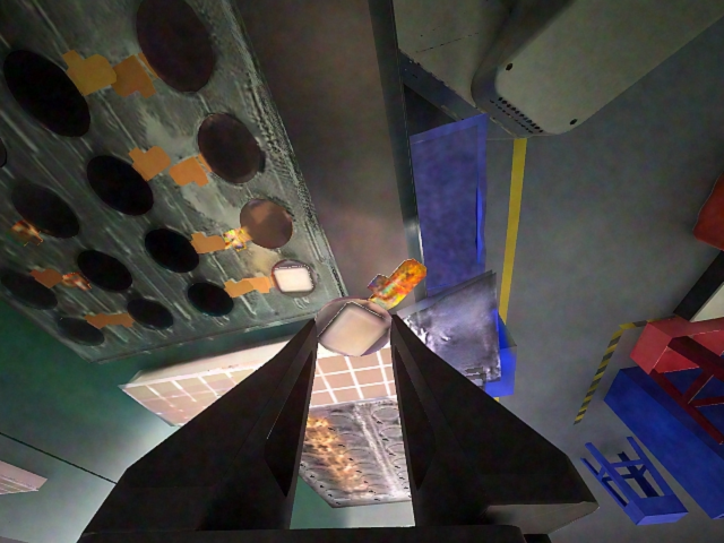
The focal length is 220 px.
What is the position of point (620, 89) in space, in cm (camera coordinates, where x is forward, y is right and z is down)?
(39.2, 46.4, -32.6)

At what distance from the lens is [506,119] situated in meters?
0.514

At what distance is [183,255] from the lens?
18.7cm

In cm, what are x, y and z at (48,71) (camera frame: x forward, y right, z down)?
(12.7, -18.3, -11.6)

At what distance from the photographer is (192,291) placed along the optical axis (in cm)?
20.7

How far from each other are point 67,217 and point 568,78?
0.715m

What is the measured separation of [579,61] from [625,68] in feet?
0.239

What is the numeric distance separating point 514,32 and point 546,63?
0.085 m

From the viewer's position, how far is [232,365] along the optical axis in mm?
230

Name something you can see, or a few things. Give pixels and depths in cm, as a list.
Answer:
- dark grey tray (172, 208): 16.7 cm

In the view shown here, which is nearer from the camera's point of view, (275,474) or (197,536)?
(197,536)

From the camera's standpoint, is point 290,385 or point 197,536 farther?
point 290,385

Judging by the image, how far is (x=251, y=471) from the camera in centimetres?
4.9

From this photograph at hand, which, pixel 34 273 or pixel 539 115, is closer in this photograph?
pixel 34 273

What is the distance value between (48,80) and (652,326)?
215.1 centimetres

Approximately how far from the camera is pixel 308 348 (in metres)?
0.093

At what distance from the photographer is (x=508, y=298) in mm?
1143

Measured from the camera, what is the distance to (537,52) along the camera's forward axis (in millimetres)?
379
